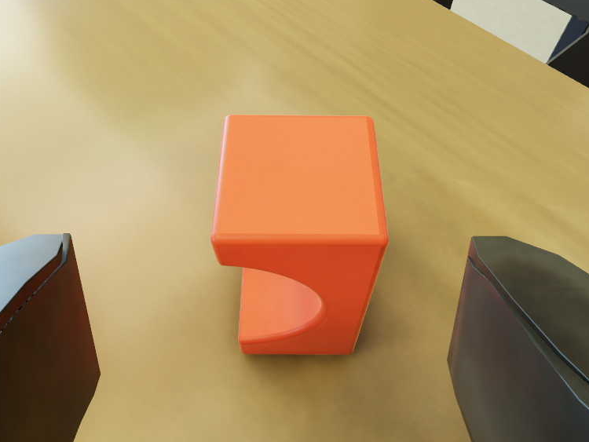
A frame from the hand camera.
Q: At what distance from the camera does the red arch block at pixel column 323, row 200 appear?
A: 3.3 inches
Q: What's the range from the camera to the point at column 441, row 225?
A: 6.0 inches
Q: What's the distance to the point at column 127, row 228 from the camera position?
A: 5.9 inches
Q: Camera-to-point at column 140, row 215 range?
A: 6.0 inches
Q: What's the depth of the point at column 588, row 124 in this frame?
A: 6.9 inches
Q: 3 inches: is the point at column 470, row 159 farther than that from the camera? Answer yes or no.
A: yes
